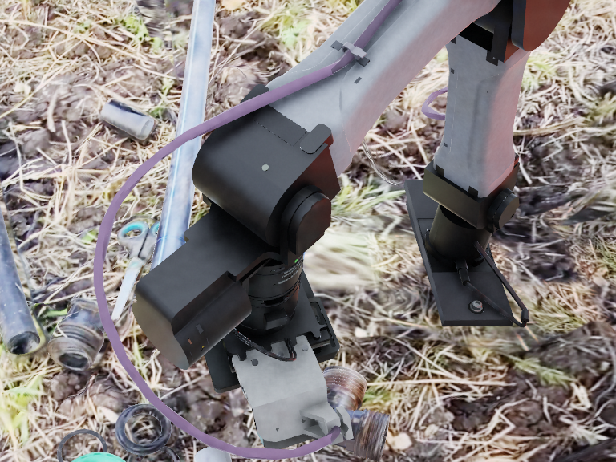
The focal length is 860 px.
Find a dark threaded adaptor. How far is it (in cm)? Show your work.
Position in the image: (86, 342)
Endpoints: (60, 320), (103, 343)
Span in the image = √((103 − 60)² + (343 − 320)²) = 49 px
Physical span ≈ 4.8 cm
Depth = focal length × physical span ÷ span in the image = 860 × 4.8 ÷ 49 = 84.2 cm
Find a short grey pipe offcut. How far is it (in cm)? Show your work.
Position in the image: (133, 123)
Endpoints: (103, 105), (151, 131)
Span in the image = √((151 − 103)² + (131 − 105)²) = 55 px
Physical span ≈ 6.9 cm
Depth = focal length × physical span ÷ span in the image = 860 × 6.9 ÷ 55 = 107.9 cm
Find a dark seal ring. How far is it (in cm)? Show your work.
Position in the image: (139, 408)
Endpoints: (122, 412), (161, 448)
Span in the image = √((161 − 122)² + (448 − 412)²) = 53 px
Physical span ≈ 5.2 cm
Depth = focal length × physical span ÷ span in the image = 860 × 5.2 ÷ 53 = 84.4 cm
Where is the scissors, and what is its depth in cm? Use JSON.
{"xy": [137, 247], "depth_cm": 94.9}
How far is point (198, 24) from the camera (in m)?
1.009
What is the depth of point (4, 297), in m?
0.847
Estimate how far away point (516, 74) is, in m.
0.695
